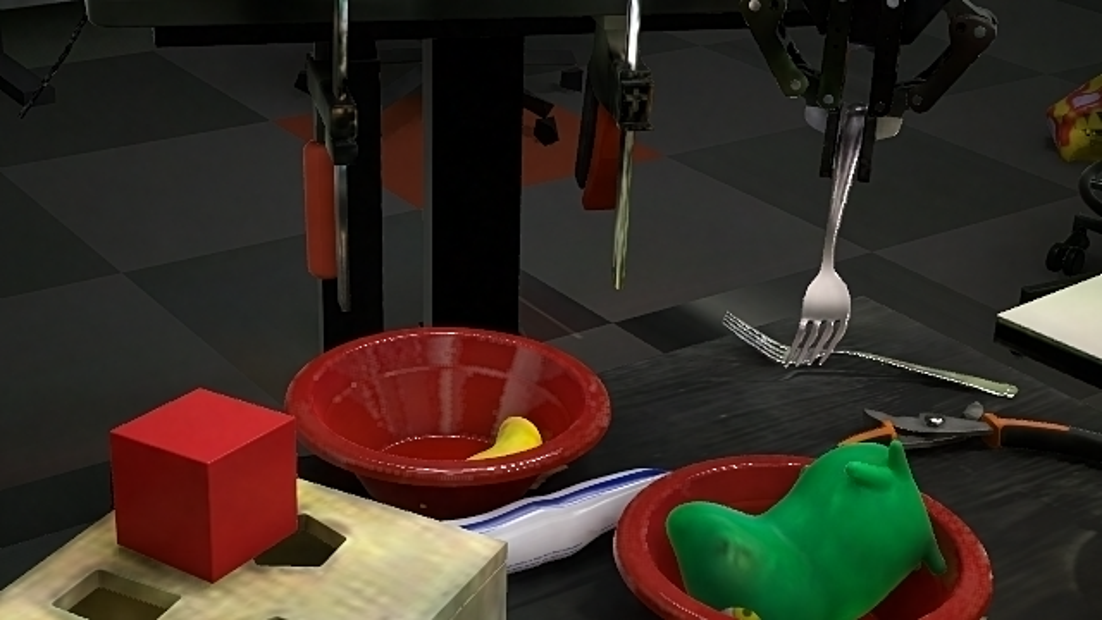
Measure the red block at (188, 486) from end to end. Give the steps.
Real size ≈ 6.5 cm
Edges: (114, 488), (296, 484)
Apparent size = √((296 − 114)² + (488 − 484)²) = 182 px
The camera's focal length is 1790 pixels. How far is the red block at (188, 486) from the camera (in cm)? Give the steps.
Depth = focal length × real size ÷ apparent size = 1790 × 6.5 ÷ 182 = 63.9 cm
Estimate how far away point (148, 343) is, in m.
2.785
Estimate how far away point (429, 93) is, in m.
1.301
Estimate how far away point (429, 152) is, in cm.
131.8
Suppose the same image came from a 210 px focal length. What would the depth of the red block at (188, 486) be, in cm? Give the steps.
Depth = focal length × real size ÷ apparent size = 210 × 6.5 ÷ 182 = 7.5 cm
